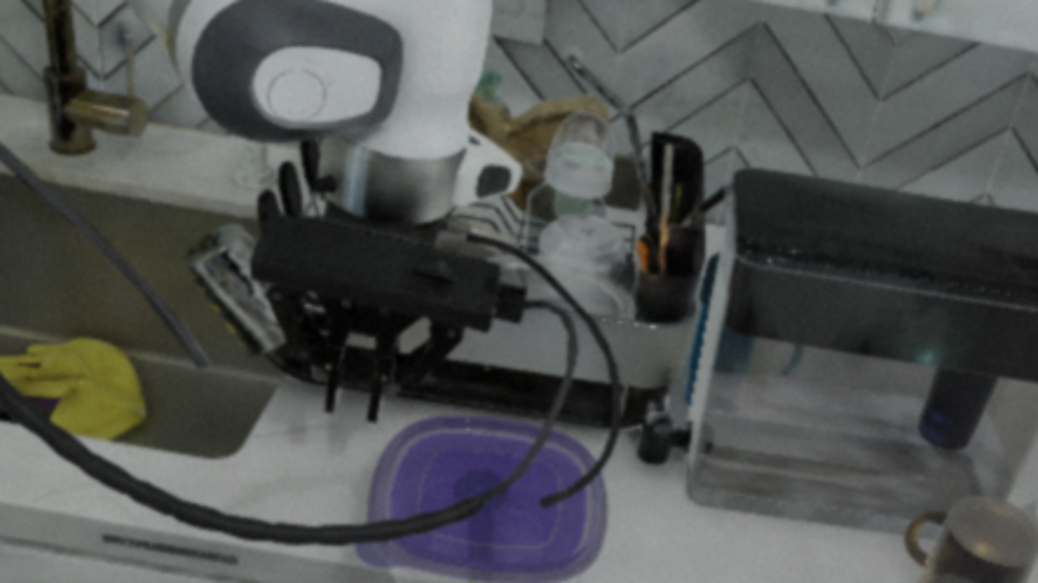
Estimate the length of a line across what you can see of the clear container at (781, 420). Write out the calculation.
True span ≈ 27.7 cm
Opposite edges: (703, 340), (1036, 444)
Span in the image = sqrt((1036 - 703)^2 + (444 - 340)^2) = 349 px
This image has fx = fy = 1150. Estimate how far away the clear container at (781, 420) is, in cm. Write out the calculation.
Depth = focal length * true span / span in the image = 1150 * 27.7 / 349 = 91.3 cm
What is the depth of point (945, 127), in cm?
129.6
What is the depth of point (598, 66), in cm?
129.5
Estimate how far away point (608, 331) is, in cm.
95.0
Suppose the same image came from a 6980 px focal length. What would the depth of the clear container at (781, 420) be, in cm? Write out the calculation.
Depth = focal length * true span / span in the image = 6980 * 27.7 / 349 = 554.0 cm
